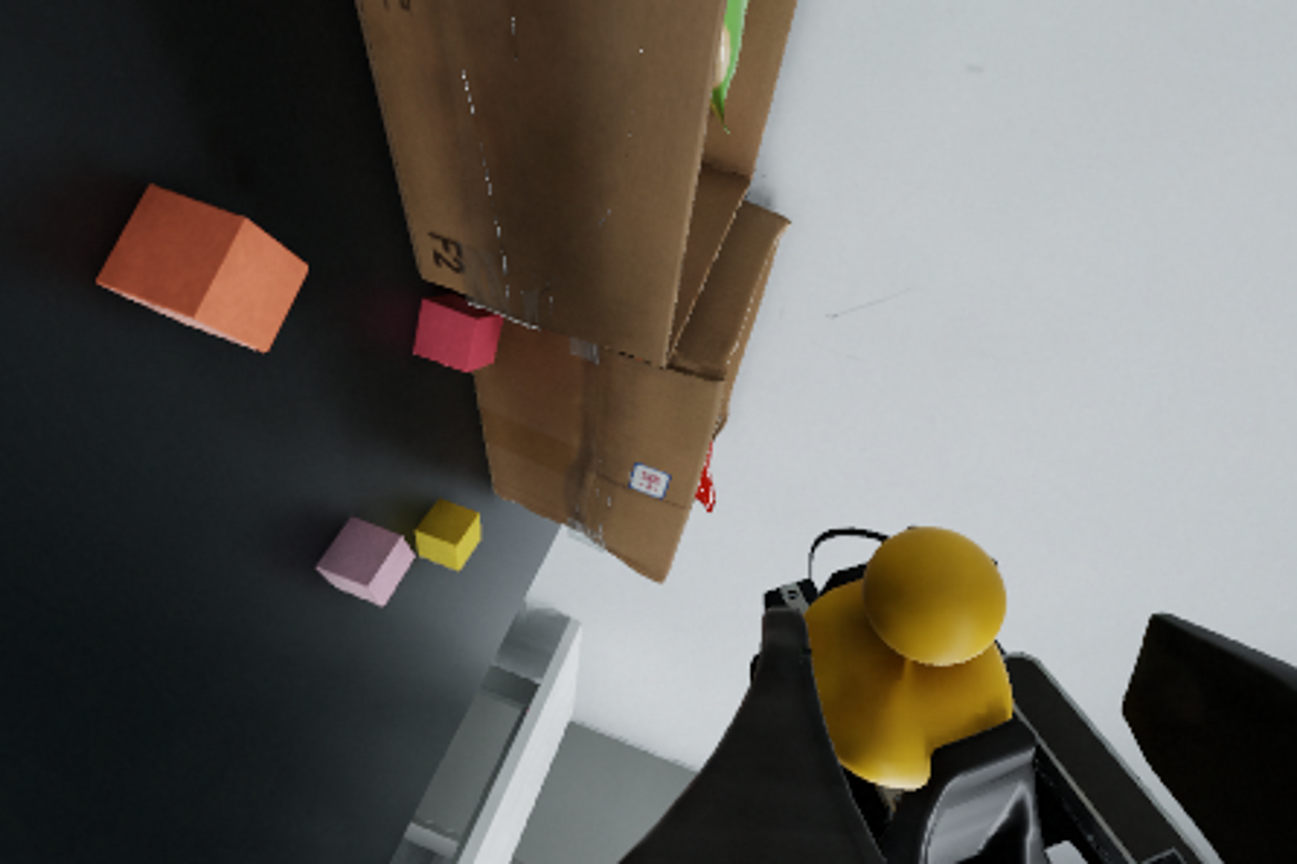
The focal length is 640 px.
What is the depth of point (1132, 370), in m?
0.509
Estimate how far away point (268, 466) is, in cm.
30.3
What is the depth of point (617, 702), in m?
1.883
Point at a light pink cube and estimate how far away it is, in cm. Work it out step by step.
Pixel: (376, 562)
Edge pixels: (334, 539), (401, 581)
Span in the image = sqrt((401 - 334)^2 + (581 - 539)^2) = 79 px
Physical span ≈ 4.7 cm
Depth = focal length * physical span / span in the image = 640 * 4.7 / 79 = 38.1 cm
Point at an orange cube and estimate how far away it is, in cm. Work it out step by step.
Pixel: (175, 254)
Edge pixels: (179, 319), (233, 212)
Span in the image = sqrt((233 - 179)^2 + (319 - 212)^2) = 120 px
Physical span ≈ 3.7 cm
Depth = focal length * physical span / span in the image = 640 * 3.7 / 120 = 19.7 cm
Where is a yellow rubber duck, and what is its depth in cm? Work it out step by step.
Pixel: (926, 589)
Edge pixels: (892, 535), (931, 752)
Span in the image = sqrt((931 - 892)^2 + (752 - 535)^2) = 220 px
Physical span ≈ 4.3 cm
Depth = focal length * physical span / span in the image = 640 * 4.3 / 220 = 12.5 cm
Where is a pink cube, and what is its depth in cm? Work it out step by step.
Pixel: (446, 336)
Edge pixels: (419, 323), (496, 342)
Span in the image = sqrt((496 - 419)^2 + (342 - 323)^2) = 79 px
Physical span ≈ 4.6 cm
Depth = focal length * physical span / span in the image = 640 * 4.6 / 79 = 37.3 cm
